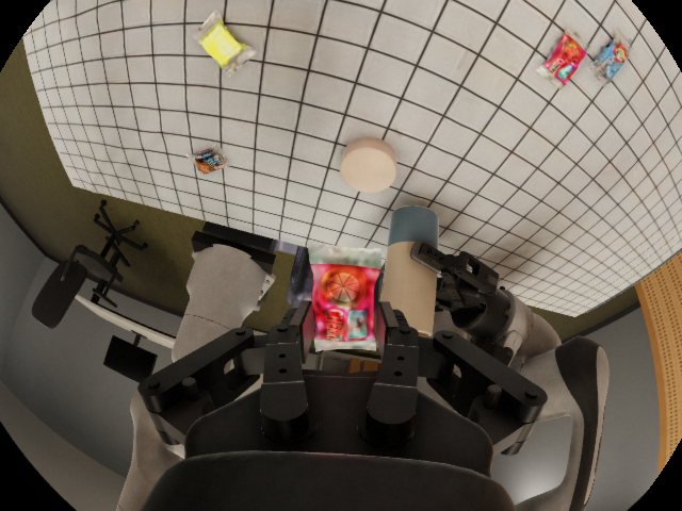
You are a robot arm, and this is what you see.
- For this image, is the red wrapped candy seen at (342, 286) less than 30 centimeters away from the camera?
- Yes.
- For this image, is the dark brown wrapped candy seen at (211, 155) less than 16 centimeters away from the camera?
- No.
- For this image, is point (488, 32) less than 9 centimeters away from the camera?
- No.
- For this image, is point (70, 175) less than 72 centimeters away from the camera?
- Yes.
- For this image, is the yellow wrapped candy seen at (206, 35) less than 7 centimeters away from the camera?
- No.
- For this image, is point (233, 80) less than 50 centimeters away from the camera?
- Yes.
